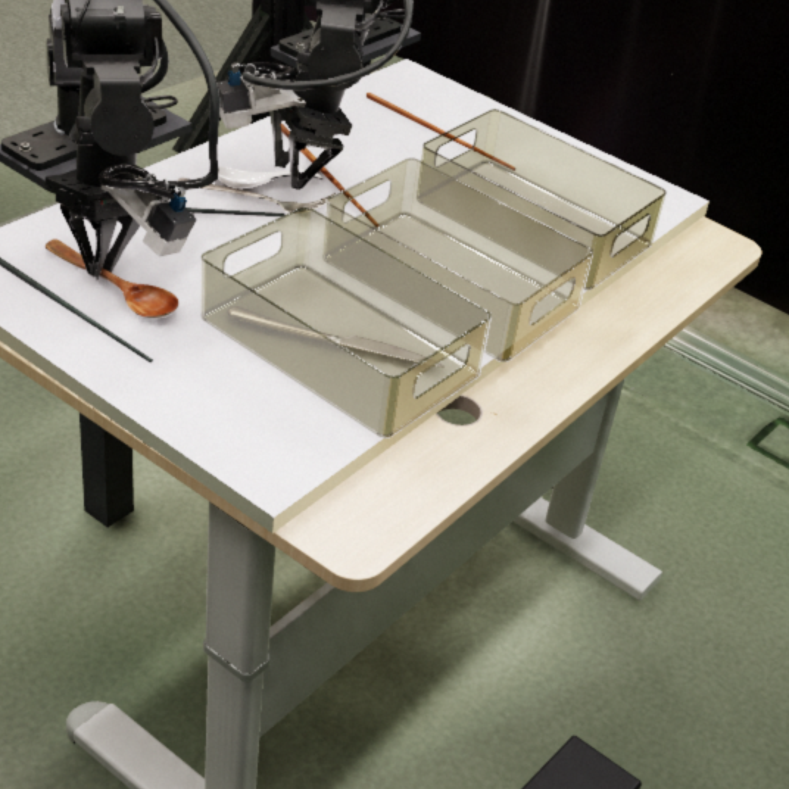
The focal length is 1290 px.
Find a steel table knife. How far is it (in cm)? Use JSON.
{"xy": [352, 340], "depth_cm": 131.2}
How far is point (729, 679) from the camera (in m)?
1.88
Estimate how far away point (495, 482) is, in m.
1.23
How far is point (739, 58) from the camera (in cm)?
251.3
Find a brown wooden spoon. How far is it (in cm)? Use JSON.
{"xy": [150, 303], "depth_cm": 131.4}
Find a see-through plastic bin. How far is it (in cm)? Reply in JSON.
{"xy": [321, 270], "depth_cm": 139.5}
